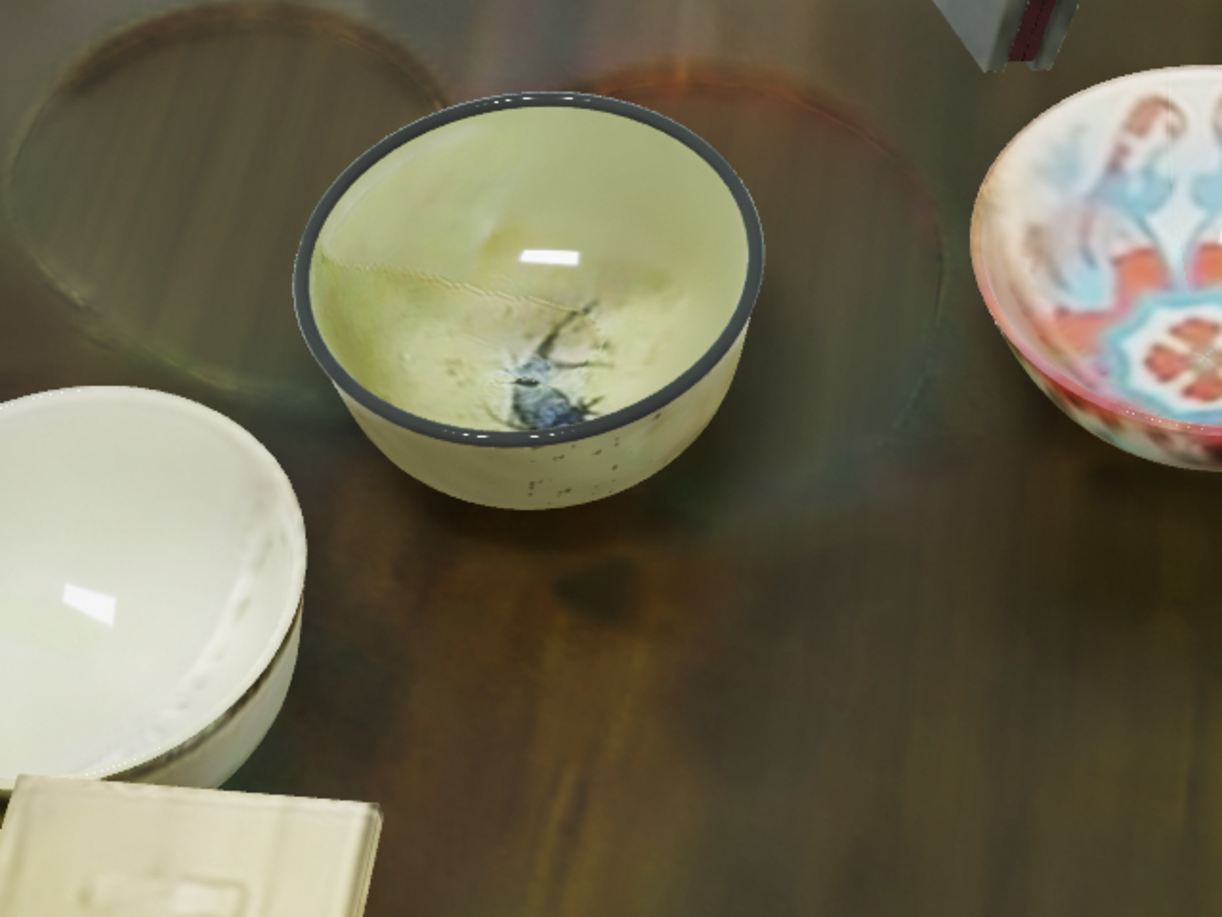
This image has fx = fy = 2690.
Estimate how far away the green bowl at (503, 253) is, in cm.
68.0
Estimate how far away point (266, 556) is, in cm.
63.2
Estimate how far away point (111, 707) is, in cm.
63.7
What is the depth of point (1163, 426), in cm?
61.1
